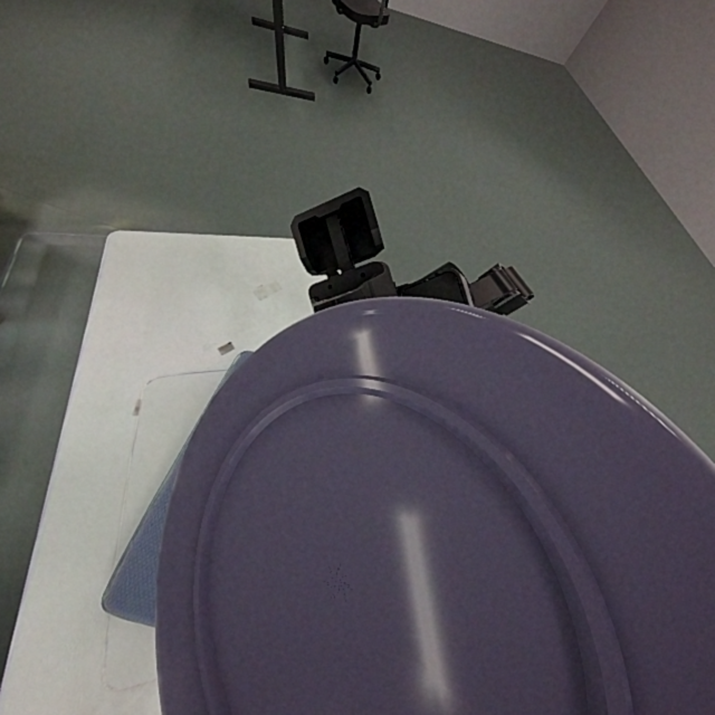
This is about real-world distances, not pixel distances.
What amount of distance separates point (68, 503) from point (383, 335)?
0.64m

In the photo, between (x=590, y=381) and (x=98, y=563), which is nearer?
(x=590, y=381)

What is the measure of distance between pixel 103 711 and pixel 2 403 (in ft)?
4.71

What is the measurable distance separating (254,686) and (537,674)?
0.07 metres

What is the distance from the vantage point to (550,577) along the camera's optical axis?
4.7 cm

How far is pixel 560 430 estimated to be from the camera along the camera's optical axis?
51mm

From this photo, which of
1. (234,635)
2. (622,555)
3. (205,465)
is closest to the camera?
(622,555)

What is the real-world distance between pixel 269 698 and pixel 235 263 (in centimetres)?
70.7

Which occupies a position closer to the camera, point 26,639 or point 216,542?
point 216,542

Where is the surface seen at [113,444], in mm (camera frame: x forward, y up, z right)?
(429, -160, -450)

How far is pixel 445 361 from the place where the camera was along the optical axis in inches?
2.54

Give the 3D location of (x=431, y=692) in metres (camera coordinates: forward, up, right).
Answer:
(0.049, -0.071, 0.016)

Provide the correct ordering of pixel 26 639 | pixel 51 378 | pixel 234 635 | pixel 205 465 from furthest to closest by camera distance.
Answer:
1. pixel 51 378
2. pixel 26 639
3. pixel 205 465
4. pixel 234 635

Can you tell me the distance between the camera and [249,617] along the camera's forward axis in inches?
2.73

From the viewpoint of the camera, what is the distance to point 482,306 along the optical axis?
13.01 inches

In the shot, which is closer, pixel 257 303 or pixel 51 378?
pixel 257 303

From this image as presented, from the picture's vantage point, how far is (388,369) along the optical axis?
71mm

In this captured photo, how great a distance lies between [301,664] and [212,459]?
0.213 feet

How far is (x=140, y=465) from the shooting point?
1.401ft

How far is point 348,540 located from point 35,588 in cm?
63.8

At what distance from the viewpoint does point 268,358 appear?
9.1 centimetres

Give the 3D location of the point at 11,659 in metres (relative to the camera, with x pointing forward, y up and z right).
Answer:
(0.325, -0.422, -0.483)

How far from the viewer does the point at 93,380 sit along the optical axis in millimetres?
456
